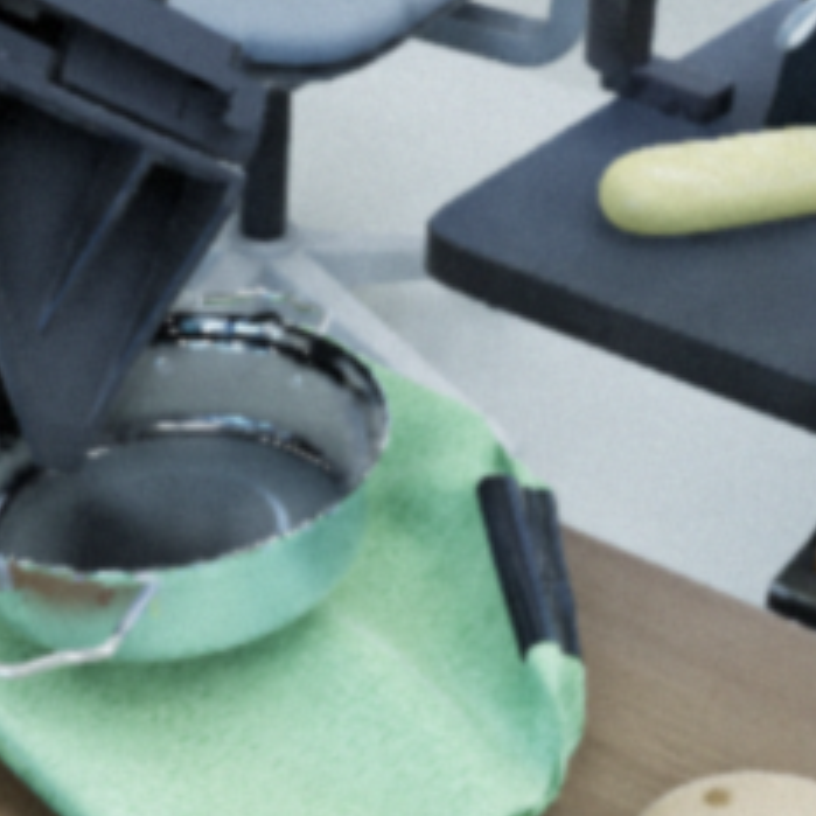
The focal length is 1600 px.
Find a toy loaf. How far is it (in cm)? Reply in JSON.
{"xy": [796, 180], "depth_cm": 52.5}
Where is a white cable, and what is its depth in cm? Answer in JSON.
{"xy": [786, 36], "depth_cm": 44.1}
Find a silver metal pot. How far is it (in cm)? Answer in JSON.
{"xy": [218, 453], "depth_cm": 38.2}
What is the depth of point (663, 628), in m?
0.369
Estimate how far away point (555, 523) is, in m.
0.365
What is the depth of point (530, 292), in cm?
49.8
